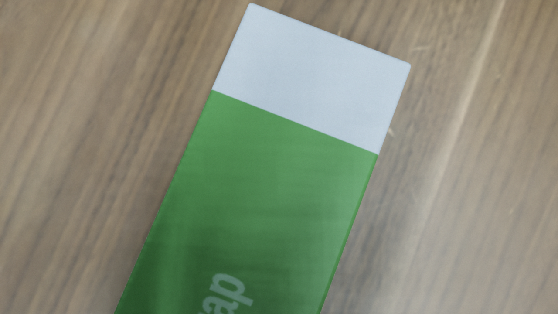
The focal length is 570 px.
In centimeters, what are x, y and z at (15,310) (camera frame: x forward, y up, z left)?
(22.7, -6.1, 10.5)

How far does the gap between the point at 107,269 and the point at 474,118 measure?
6.61 inches

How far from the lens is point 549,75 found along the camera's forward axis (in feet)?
0.826

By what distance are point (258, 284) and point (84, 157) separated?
107 millimetres

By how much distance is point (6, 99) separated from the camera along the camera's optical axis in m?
0.243

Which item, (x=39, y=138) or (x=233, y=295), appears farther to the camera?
(x=39, y=138)

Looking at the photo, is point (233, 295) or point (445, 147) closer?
point (233, 295)

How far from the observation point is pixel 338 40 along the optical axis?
189 millimetres

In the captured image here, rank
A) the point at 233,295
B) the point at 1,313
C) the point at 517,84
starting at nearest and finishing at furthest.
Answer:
the point at 233,295
the point at 1,313
the point at 517,84

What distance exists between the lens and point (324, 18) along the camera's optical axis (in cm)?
25.3

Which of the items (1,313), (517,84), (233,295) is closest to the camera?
(233,295)

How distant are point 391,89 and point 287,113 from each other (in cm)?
3.5

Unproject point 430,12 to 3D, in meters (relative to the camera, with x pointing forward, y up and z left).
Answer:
(0.255, 0.065, -0.068)

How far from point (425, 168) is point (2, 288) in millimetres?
180

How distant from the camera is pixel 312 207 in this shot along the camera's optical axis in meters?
0.179

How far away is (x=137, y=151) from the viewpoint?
0.240 m

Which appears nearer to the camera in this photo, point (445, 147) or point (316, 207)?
point (316, 207)

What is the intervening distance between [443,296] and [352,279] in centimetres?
3.8

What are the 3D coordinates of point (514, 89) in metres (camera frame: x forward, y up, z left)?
(0.250, 0.030, -0.104)

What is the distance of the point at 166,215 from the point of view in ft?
0.580

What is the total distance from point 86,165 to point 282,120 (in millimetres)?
100

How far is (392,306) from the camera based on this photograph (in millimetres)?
232

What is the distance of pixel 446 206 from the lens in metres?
0.240
